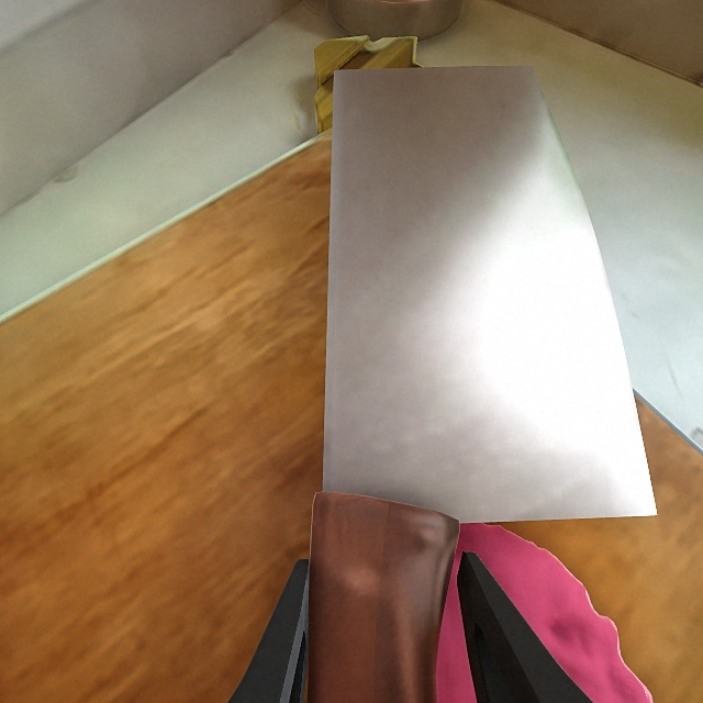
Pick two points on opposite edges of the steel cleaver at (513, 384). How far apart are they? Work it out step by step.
Real size ≈ 9.7 cm
Opposite edges: (325, 383), (631, 386)
Size in pixels = √((631 − 325)² + (386 − 383)²) = 306 px
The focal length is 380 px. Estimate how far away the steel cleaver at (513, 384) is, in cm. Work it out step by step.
Depth = focal length × real size / size in pixels = 380 × 9.7 / 306 = 12.0 cm
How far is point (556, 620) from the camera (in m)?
0.121
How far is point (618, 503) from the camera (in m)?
0.107
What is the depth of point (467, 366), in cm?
12.2
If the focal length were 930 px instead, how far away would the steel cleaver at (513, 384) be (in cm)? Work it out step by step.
Depth = focal length × real size / size in pixels = 930 × 9.7 / 306 = 29.5 cm
